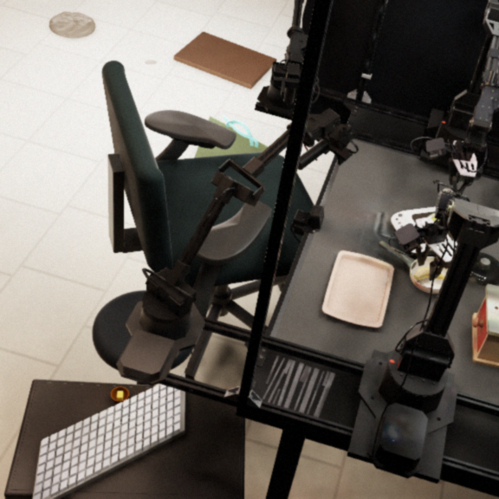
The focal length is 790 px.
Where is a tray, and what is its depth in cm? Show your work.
Location: (364, 286)
Edge pixels: (329, 281), (388, 296)
Span in the image = √((388 - 329)² + (296 - 281)²) = 61 px
True span ≈ 14.6 cm
Distance from the camera = focal length · true span / span in the image = 790 · 14.6 / 61 = 189.1 cm
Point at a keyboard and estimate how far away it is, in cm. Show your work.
Location: (145, 432)
Edge pixels: (35, 477), (185, 402)
Span in the image = √((185 - 35)² + (477 - 402)²) = 168 px
True span ≈ 36.0 cm
Distance from the camera = focal length · true span / span in the image = 790 · 36.0 / 168 = 169.3 cm
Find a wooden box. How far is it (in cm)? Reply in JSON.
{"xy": [496, 327], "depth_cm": 173.5}
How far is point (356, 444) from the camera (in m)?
1.550
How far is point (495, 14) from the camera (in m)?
2.047
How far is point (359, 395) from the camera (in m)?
1.633
